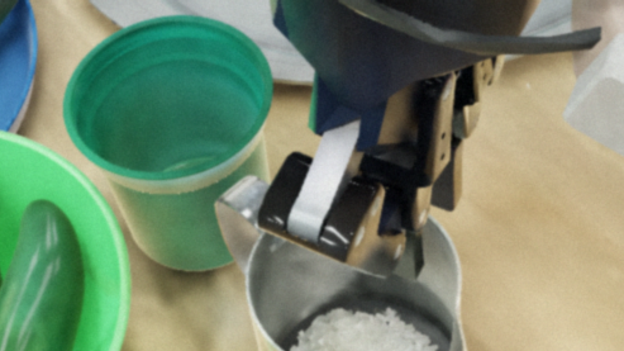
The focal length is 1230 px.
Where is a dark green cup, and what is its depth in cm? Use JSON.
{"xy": [157, 127], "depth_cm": 50.8}
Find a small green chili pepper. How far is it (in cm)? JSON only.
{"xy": [52, 284], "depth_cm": 44.0}
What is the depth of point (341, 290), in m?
0.475
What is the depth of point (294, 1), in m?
0.296
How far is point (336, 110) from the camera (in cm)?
31.7
